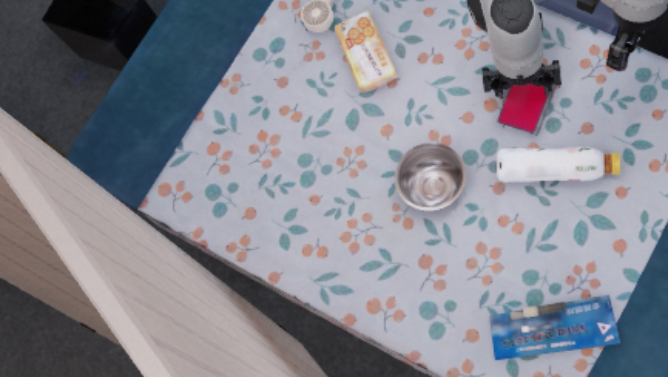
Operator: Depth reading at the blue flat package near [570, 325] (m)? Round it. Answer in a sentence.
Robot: The camera is separated from the blue flat package near [570, 325] by 1.9 meters.
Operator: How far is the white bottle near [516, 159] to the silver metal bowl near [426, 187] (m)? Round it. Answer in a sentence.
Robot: The distance from the white bottle near [516, 159] to the silver metal bowl near [426, 187] is 0.2 meters.
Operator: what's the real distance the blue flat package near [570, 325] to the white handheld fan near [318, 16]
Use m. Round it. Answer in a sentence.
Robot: The actual distance between the blue flat package near [570, 325] and the white handheld fan near [318, 16] is close to 0.8 meters.
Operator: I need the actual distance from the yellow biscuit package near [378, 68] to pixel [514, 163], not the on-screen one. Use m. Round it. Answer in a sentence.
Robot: As the crow flies, the yellow biscuit package near [378, 68] to pixel [514, 163] is 0.3 meters.
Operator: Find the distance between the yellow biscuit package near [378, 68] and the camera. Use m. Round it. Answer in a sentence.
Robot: The yellow biscuit package near [378, 68] appears at a camera distance of 2.2 meters.
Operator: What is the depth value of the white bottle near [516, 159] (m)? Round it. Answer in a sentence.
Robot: From the lens, the white bottle near [516, 159] is about 2.0 meters away.
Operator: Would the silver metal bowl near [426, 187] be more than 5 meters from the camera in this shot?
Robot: No
